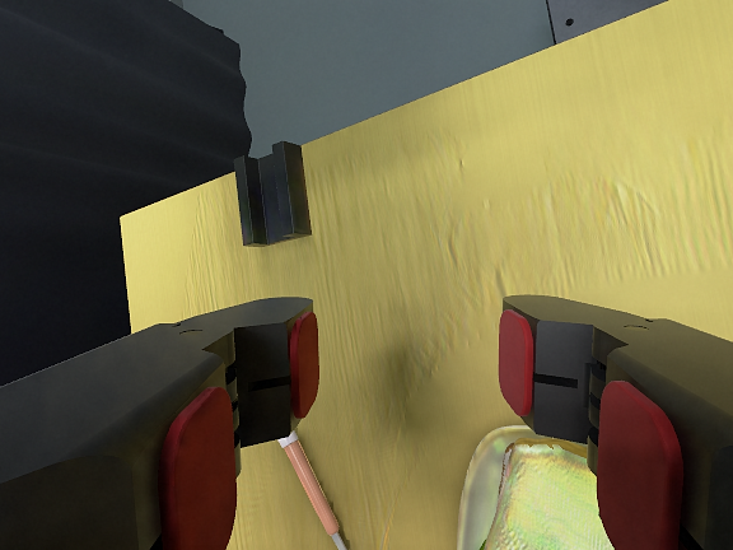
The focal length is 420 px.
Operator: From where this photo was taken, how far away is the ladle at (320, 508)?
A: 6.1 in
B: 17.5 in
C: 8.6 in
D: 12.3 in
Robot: D
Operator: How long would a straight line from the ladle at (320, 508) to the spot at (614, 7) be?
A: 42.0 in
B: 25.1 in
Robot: B
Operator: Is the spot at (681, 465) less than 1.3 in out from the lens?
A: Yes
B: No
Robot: B
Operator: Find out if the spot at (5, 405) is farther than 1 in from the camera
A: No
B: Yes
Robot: B
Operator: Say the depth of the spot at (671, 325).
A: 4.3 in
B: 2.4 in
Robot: A
